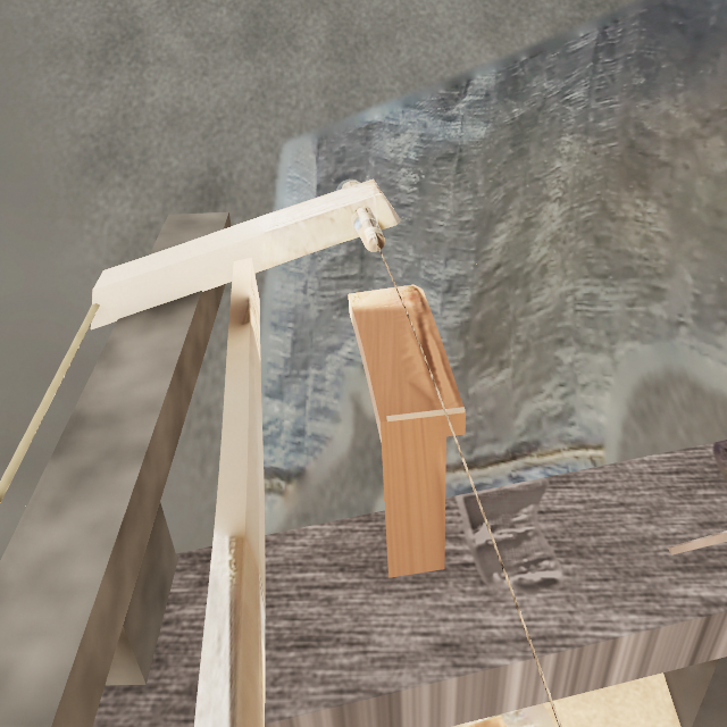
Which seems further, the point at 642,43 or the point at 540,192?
the point at 540,192

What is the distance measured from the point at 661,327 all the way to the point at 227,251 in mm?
885

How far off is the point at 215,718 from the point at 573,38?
2.742 feet

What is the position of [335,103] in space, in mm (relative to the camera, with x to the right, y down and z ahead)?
(-33, -306, 901)

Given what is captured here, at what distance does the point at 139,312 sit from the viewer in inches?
24.06

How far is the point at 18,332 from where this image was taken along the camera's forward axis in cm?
107.3

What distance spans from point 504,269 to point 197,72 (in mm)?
497

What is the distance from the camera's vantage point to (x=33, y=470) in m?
1.333

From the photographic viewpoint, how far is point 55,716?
34.2cm

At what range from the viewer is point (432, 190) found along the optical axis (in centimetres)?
98.6

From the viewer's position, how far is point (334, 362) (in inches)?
47.84

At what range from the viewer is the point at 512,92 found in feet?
3.005

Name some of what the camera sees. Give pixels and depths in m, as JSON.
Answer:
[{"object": "small brown wooden block", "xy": [419, 414], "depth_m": 0.465}]

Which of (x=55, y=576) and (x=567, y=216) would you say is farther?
(x=567, y=216)

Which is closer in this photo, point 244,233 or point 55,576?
point 55,576

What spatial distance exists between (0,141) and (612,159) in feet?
2.457

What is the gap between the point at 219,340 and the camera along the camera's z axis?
1138mm

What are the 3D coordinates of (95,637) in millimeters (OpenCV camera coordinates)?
(-137, 140, 391)
